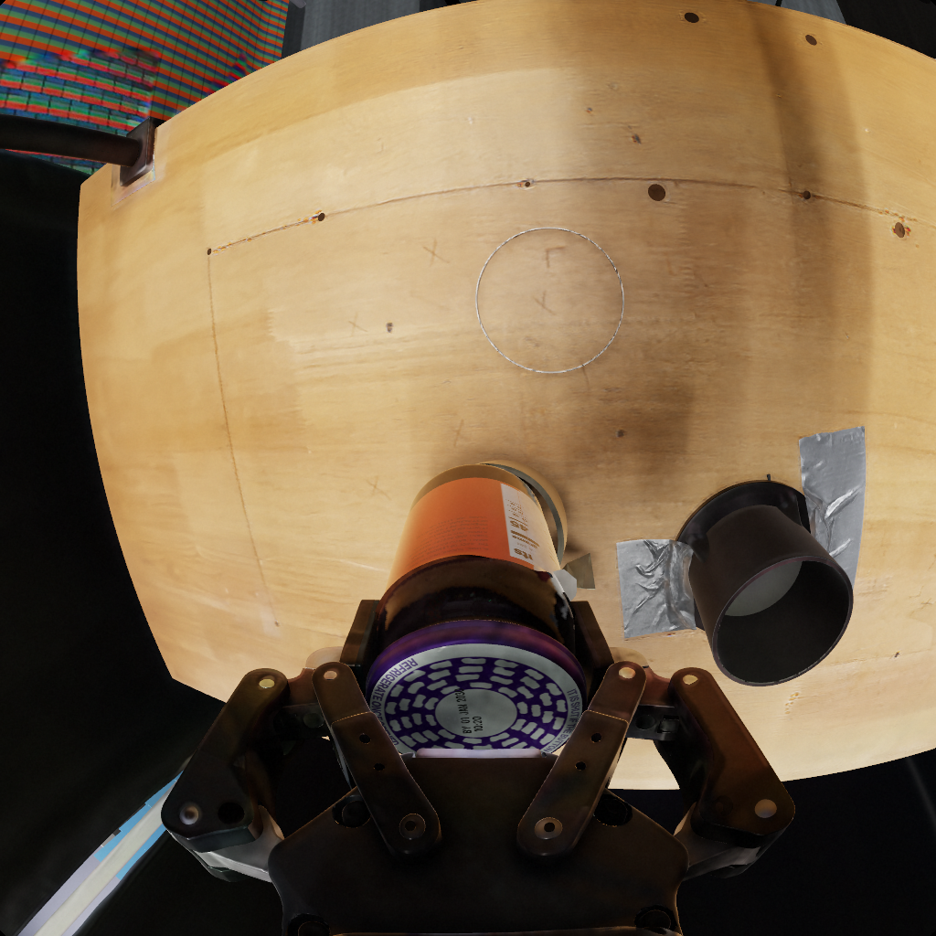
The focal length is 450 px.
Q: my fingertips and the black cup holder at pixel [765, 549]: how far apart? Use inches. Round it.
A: ~5 in
